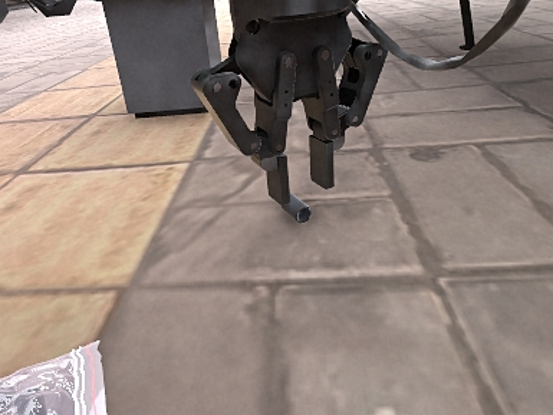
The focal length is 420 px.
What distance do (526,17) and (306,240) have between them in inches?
41.93

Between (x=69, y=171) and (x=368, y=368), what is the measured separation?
381 mm

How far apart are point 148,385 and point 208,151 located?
0.30 metres

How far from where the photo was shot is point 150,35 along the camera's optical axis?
538 mm

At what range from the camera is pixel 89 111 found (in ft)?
2.16

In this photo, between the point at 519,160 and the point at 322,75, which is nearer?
the point at 322,75

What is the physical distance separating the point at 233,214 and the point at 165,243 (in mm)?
61

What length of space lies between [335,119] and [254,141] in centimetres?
6.2

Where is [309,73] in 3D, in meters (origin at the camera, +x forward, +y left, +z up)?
(0.267, -0.021, 0.087)

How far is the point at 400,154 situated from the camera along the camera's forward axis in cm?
43.1

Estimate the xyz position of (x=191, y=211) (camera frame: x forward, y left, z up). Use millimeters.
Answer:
(362, 74, -2)

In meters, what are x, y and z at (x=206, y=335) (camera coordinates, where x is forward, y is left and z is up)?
(0.244, 0.040, -0.071)

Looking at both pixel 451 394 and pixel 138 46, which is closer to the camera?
pixel 451 394

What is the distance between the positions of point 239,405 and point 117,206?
235 mm

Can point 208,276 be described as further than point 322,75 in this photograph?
Yes

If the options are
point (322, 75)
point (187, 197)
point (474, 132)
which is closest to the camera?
point (322, 75)

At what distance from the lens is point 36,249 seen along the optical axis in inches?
12.94

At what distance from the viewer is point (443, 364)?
0.721 feet

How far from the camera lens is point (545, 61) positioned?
69.4 centimetres

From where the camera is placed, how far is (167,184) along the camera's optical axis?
410mm

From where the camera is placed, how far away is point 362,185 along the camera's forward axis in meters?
0.38

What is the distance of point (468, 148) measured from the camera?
430 millimetres

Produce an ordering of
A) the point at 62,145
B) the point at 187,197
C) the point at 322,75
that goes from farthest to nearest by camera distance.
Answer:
the point at 62,145 → the point at 187,197 → the point at 322,75
